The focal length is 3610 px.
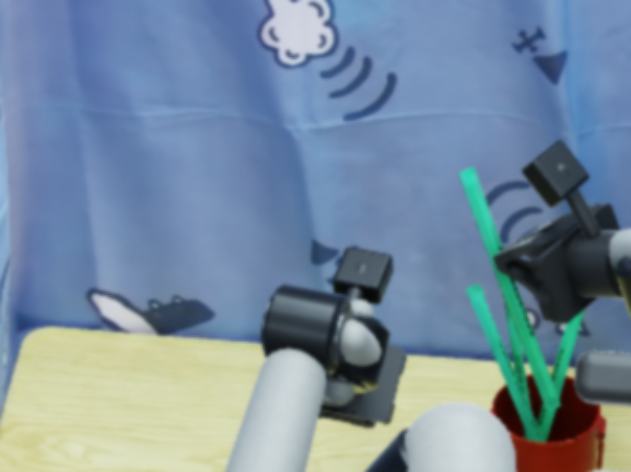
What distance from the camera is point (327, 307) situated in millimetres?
2852

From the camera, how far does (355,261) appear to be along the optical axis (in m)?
3.041

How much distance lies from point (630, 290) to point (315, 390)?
0.982 ft

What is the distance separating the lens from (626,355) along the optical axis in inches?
94.94

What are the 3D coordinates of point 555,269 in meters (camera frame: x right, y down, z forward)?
(0.203, 0.028, 3.050)

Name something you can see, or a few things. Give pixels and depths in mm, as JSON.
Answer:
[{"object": "green straw", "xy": [539, 367], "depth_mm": 3185}]

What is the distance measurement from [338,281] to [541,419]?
315 millimetres

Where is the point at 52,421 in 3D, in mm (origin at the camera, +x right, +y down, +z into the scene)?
(-247, 174, 3392)

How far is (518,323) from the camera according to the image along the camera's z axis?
3.170 metres

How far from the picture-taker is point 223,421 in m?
3.387

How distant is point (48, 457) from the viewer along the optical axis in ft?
10.996

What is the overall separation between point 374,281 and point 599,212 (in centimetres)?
21.1

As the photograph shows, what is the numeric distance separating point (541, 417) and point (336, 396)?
0.390m

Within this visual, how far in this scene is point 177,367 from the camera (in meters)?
3.449

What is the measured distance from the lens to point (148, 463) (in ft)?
10.967
